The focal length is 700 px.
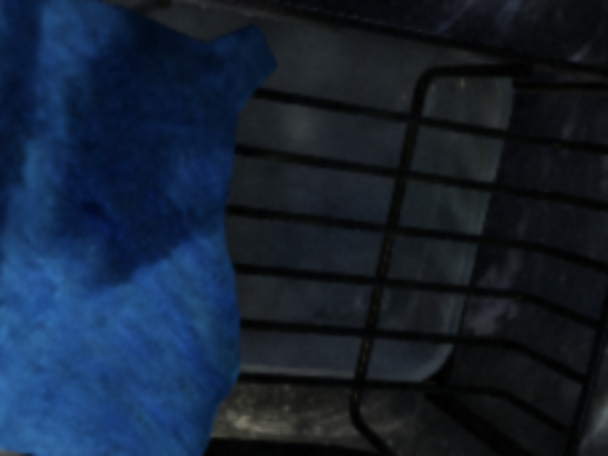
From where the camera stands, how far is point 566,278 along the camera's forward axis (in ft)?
0.904

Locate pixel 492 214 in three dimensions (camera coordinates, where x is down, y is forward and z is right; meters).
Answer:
(-0.005, 0.257, 0.061)

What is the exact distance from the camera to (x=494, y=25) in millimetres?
242

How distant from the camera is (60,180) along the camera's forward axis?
0.465 feet

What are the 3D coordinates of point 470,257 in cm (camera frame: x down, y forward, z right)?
(0.9, 23.2, 4.9)

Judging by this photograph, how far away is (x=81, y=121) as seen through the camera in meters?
0.143

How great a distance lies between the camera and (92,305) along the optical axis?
0.145 metres

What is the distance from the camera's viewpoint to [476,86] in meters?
0.232

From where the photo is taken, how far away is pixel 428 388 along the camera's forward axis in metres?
0.219

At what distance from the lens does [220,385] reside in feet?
0.501

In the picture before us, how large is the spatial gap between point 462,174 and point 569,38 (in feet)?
0.207
